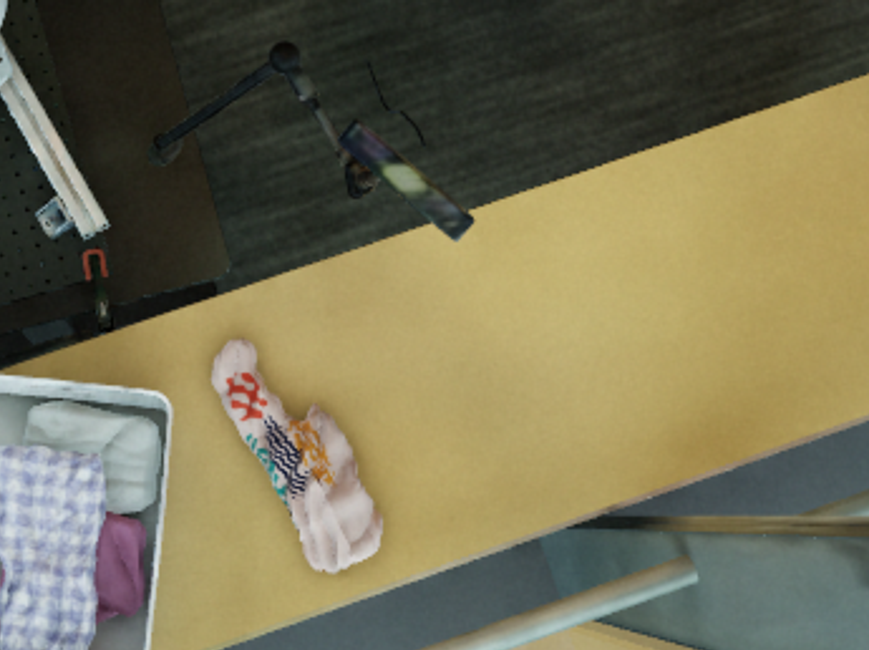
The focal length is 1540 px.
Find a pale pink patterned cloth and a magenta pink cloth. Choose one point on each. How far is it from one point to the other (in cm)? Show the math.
Pale pink patterned cloth: pixel (318, 500), depth ≈ 203.8 cm
Magenta pink cloth: pixel (124, 553), depth ≈ 203.2 cm
Difference in the image plane ≈ 26.5 cm
Depth difference = 203.8 − 203.2 = 0.6 cm
Straight-line distance = √(difference in the image plane² + depth difference²) = √(26.5² + 0.6²) = 26.5 cm
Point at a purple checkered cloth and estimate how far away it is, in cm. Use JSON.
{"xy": [11, 510], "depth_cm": 197.1}
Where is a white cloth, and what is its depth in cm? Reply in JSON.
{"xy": [102, 429], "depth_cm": 201.6}
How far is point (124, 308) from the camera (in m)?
2.826
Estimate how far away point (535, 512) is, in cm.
210.3
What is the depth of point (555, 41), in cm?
292.2
